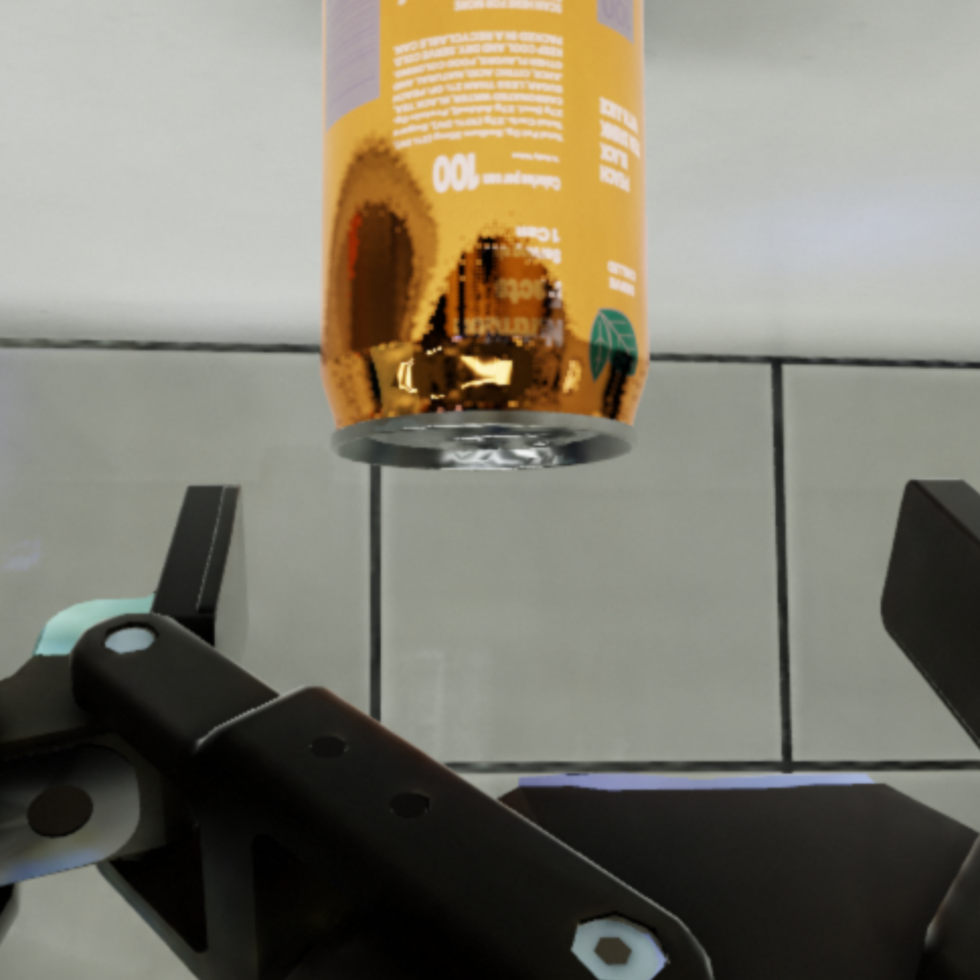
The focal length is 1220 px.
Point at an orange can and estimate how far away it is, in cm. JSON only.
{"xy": [424, 339], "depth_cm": 19.1}
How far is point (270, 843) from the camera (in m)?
0.096
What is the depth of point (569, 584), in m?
0.590
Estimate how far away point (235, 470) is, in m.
0.581
